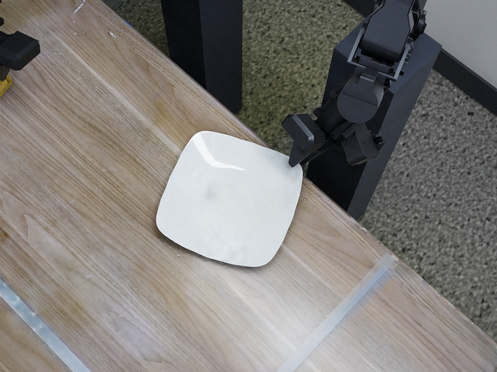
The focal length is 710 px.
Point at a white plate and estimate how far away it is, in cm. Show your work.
Pixel: (239, 196)
Edge pixels: (169, 178), (291, 221)
Apparent span = √((291 - 169)² + (221 - 178)²) = 129 px
Actual span ≈ 21.1 cm
Depth = focal length × actual span / apparent span = 710 × 21.1 / 129 = 116.1 cm
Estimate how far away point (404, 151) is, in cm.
217.1
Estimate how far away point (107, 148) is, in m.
1.202
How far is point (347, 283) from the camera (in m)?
1.117
